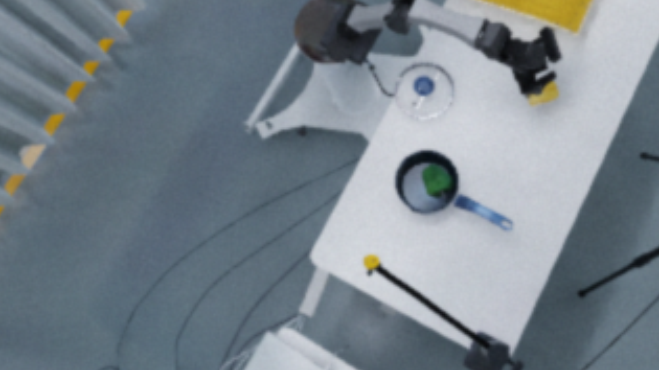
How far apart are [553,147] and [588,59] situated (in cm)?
28.2

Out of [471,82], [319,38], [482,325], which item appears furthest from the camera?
[319,38]

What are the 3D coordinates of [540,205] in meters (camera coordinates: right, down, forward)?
(0.579, 0.057, 2.090)

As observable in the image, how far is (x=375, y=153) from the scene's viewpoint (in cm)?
219.0

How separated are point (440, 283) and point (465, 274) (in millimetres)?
71

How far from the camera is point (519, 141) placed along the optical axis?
6.998 feet

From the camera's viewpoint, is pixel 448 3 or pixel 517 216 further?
pixel 448 3

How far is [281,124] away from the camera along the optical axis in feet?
9.805

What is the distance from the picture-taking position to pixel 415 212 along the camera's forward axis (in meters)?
2.127

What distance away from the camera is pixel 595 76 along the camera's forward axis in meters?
2.136

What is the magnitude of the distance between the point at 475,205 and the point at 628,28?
2.308 ft

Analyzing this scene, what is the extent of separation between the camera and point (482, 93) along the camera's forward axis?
2177mm

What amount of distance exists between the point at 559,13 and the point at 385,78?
90.8 cm

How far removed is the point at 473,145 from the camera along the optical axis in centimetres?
215.1

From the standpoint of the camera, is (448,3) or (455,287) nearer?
(455,287)

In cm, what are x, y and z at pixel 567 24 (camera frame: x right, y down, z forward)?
(69.2, -46.5, 216.3)

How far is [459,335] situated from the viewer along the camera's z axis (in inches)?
81.05

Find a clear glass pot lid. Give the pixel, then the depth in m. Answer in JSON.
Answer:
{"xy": [434, 88], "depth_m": 2.143}
